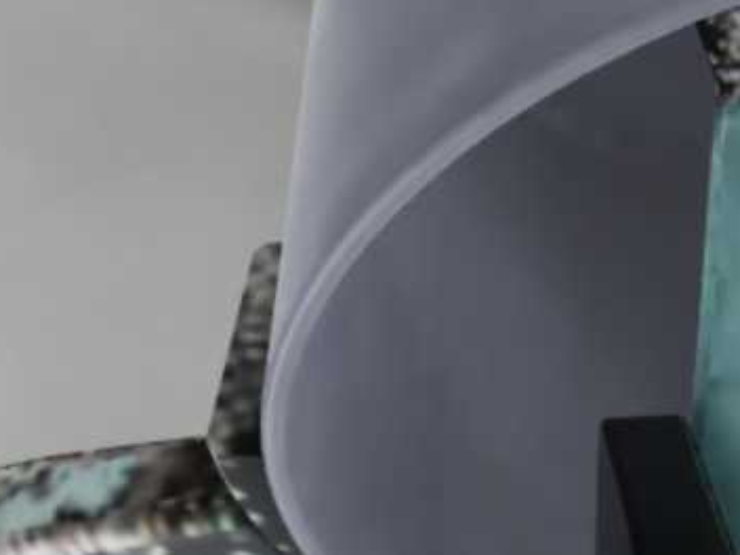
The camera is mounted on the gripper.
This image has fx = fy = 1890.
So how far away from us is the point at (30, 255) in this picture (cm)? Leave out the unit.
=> 27.3
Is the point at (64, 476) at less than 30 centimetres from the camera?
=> Yes.
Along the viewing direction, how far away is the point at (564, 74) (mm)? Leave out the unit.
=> 121
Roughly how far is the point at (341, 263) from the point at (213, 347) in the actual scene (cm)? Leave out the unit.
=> 15.4
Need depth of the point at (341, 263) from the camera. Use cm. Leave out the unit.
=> 13.7
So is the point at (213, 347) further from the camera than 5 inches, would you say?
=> Yes.
